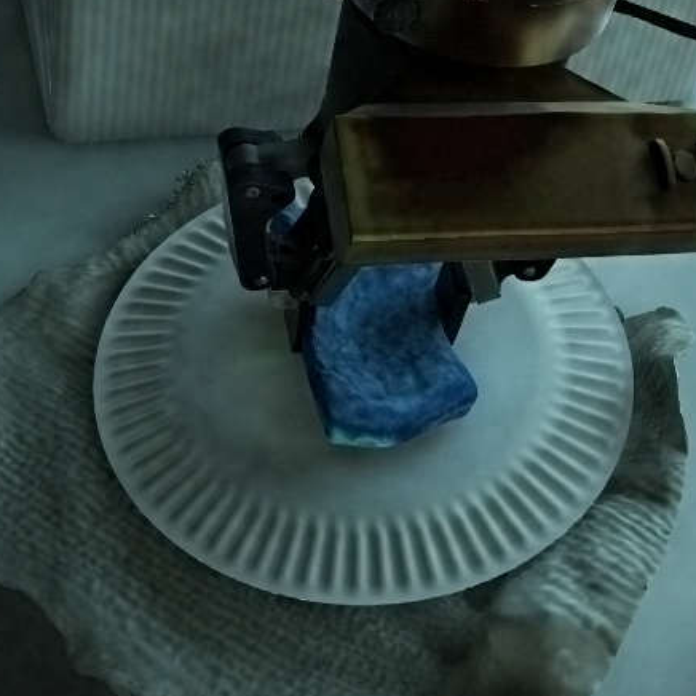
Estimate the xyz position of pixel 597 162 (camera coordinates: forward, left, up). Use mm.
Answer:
(374, -69, 51)

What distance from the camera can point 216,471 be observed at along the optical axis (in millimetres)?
533

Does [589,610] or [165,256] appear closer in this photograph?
[589,610]

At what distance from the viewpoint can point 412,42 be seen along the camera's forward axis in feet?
1.283

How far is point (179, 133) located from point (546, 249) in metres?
0.357

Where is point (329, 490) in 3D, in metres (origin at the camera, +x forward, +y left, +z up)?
(0.524, 0.007, -0.056)

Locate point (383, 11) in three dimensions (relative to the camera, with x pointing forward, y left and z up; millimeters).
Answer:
(377, -10, 93)

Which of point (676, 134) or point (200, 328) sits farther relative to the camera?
point (200, 328)

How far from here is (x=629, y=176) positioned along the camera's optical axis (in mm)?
375

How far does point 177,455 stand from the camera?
21.29 inches

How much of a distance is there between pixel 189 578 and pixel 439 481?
0.350 ft

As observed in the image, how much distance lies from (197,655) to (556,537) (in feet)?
0.480

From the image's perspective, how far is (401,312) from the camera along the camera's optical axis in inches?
21.49

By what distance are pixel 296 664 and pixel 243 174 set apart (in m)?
0.191

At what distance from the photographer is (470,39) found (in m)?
0.384

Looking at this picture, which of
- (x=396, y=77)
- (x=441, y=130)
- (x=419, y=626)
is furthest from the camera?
(x=419, y=626)

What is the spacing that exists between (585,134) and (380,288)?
0.190 meters

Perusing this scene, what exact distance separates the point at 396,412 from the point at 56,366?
0.549 feet

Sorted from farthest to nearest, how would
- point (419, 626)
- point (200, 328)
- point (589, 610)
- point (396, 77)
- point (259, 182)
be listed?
point (200, 328) > point (419, 626) > point (589, 610) > point (259, 182) > point (396, 77)

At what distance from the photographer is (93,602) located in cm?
51.6

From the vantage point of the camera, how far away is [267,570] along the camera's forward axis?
51.3 cm

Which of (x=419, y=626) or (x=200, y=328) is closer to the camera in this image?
(x=419, y=626)

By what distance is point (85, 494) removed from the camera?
0.543 m
